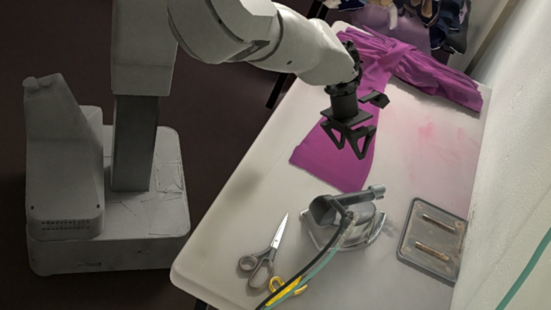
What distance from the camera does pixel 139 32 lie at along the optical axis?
4.619 feet

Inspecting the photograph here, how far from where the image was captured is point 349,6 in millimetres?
2108

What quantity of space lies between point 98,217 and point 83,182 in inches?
4.38

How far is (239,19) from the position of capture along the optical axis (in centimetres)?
73.7

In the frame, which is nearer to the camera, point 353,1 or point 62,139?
point 62,139

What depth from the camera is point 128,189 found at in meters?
1.895

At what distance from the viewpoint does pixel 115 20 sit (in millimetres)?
1402

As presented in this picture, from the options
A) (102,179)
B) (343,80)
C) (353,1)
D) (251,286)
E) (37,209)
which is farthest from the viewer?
(353,1)

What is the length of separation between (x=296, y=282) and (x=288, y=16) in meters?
0.613

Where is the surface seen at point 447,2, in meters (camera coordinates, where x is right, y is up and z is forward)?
(0.634, 0.563, 2.105)

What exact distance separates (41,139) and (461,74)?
1337 mm

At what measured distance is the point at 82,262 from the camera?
1.826 meters

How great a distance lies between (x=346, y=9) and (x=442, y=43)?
369 mm

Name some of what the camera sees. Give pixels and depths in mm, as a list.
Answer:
- scissors (272, 247): 1292 mm
- black iron power cord (339, 207): 1200 mm
- steam hose (313, 272): 1153 mm
- iron rest plate (425, 248): 1400 mm
- purple fabric garment (450, 81): 1819 mm

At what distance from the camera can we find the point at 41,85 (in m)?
1.585

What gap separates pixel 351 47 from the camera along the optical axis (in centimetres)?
113.5

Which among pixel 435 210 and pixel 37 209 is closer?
pixel 435 210

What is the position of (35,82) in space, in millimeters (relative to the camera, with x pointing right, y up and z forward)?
(-656, 197, 1558)
